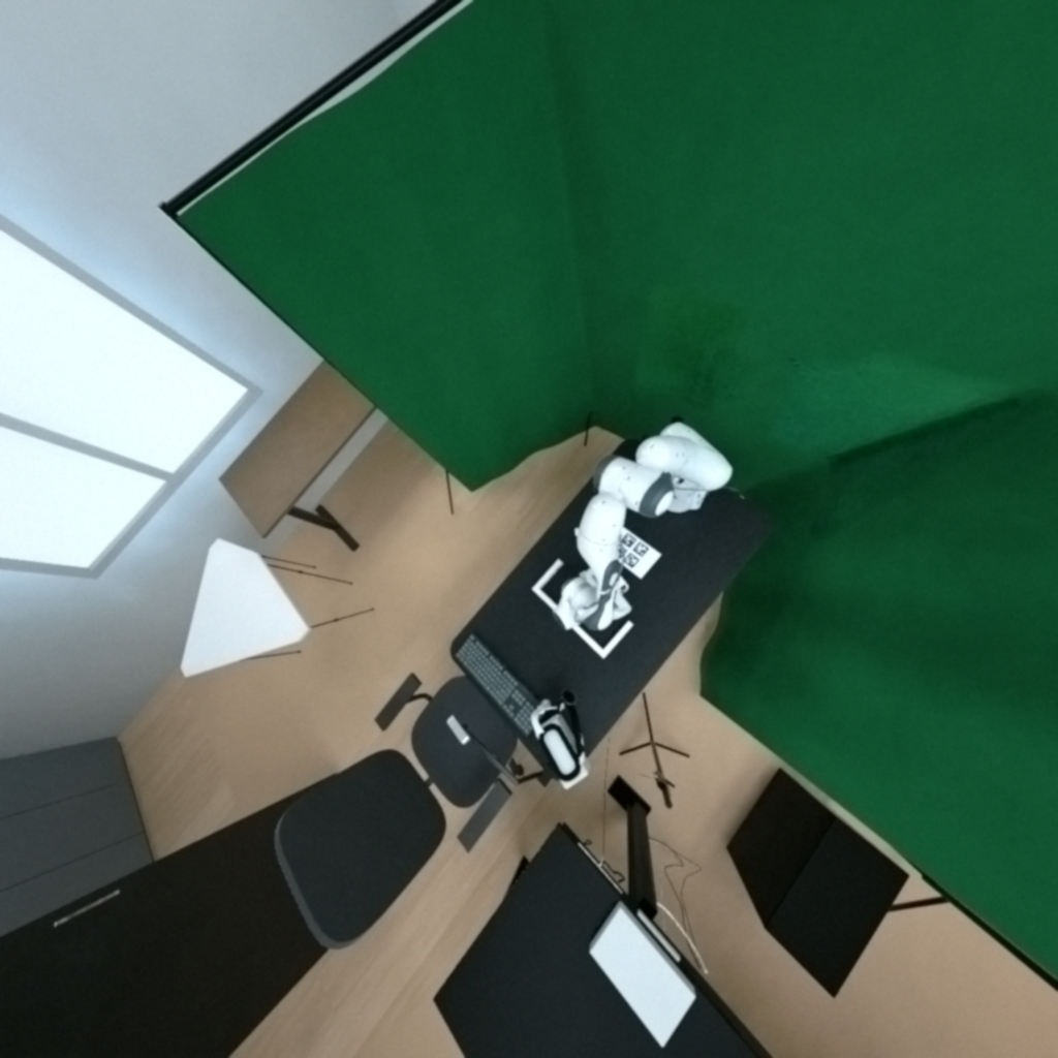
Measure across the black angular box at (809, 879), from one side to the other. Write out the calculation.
Physical size ~ 46.7 cm
Edges: (766, 930), (854, 827)
Size in pixels = sqrt((854 - 766)**2 + (930 - 827)**2) = 135 px
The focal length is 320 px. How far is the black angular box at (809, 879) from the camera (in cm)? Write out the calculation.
Distance = focal length * physical size / size in pixels = 320 * 46.7 / 135 = 110.7 cm
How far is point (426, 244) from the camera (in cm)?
109.0
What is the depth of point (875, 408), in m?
1.046
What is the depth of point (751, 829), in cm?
144.9
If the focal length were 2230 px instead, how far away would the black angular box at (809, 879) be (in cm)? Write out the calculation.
Distance = focal length * physical size / size in pixels = 2230 * 46.7 / 135 = 771.4 cm
